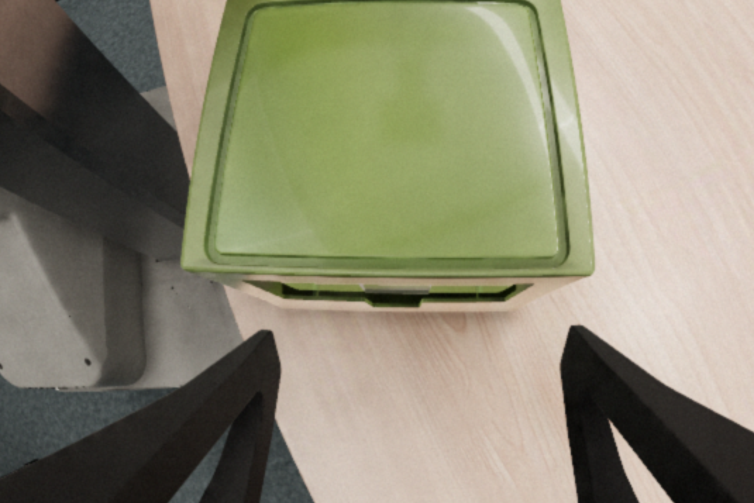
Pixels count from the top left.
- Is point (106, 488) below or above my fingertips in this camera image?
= below
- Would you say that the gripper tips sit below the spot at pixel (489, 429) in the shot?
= no
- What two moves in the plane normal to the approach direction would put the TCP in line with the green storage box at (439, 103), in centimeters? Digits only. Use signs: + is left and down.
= [-0.6, -3.6]
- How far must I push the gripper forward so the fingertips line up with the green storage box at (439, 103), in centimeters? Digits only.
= 8.1
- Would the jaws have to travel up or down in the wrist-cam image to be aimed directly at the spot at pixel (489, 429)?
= down
